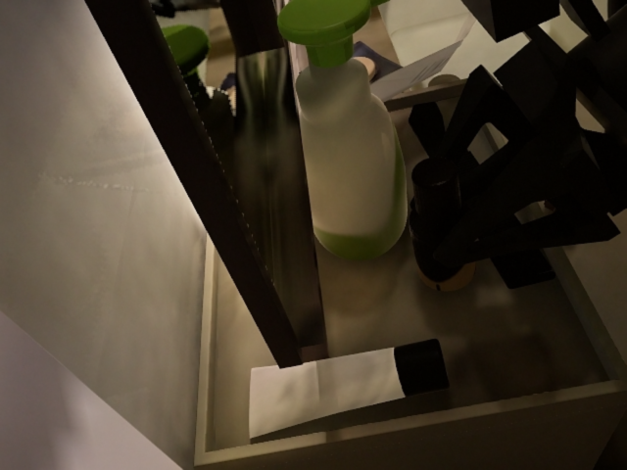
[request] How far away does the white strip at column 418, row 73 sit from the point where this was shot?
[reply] around 14.7 in
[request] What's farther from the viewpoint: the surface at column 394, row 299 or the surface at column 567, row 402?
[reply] the surface at column 394, row 299
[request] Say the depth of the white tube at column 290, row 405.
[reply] around 10.3 in
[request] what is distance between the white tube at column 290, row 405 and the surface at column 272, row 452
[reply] around 0.9 in
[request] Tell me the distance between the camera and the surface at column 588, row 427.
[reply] around 10.4 in
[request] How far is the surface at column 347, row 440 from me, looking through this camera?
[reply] around 9.7 in
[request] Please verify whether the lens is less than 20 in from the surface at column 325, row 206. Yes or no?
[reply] yes
